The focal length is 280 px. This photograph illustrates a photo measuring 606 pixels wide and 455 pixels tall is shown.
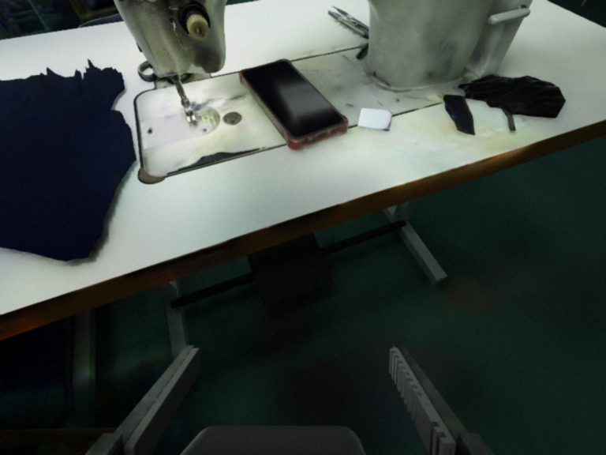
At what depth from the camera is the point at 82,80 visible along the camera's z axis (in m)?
0.409

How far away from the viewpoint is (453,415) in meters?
0.095

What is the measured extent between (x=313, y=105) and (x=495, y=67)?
0.284 meters

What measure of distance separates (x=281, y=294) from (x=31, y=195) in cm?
76.4

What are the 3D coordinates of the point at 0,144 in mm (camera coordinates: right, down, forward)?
(-357, -98, 336)

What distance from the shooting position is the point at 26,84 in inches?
15.84

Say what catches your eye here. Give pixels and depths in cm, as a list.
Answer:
- black phone (295, 118): 35.3 cm
- sewing machine tension knob (198, 22): 23.9 cm
- black cloth scraps (503, 97): 38.2 cm
- metal thread snips (355, 21): 51.6 cm
- black cloth strip (458, 117): 37.0 cm
- slide plate (167, 124): 36.9 cm

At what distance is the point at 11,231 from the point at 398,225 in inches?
42.44

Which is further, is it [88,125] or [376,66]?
[376,66]

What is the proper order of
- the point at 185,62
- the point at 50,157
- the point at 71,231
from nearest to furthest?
the point at 71,231, the point at 185,62, the point at 50,157

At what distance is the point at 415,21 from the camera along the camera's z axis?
33.7cm

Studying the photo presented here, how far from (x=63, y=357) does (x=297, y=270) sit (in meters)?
0.677

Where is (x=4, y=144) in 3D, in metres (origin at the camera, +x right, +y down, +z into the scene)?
(-0.351, -0.097, 0.335)

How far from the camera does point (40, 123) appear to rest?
355mm

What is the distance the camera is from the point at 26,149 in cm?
33.1

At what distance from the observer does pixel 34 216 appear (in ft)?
0.915

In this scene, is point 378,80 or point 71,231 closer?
point 71,231

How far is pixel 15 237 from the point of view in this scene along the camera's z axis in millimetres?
267
